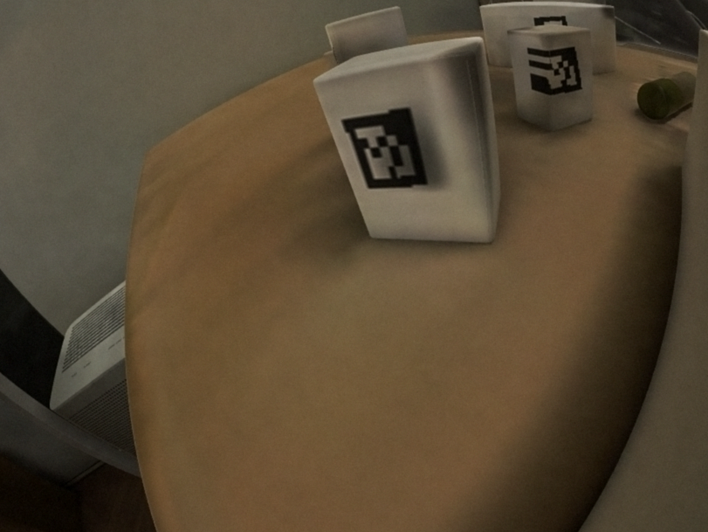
farther from lens, the dark green cylinder at (x=650, y=96) or the white printed block at (x=440, y=145): the dark green cylinder
the spot at pixel (x=496, y=119)-to-spot at pixel (x=64, y=363) depth gap: 306 millimetres
direct distance the dark green cylinder at (x=650, y=96)–the white printed block at (x=440, y=145): 136 millimetres
the spot at pixel (x=419, y=138) vs the spot at pixel (x=278, y=228) farther: the spot at pixel (x=278, y=228)
the spot at pixel (x=330, y=457) depth value: 57 millimetres
the spot at pixel (x=664, y=258) depth (from camera): 57 millimetres
the spot at pixel (x=370, y=473) z distance from camera: 52 millimetres
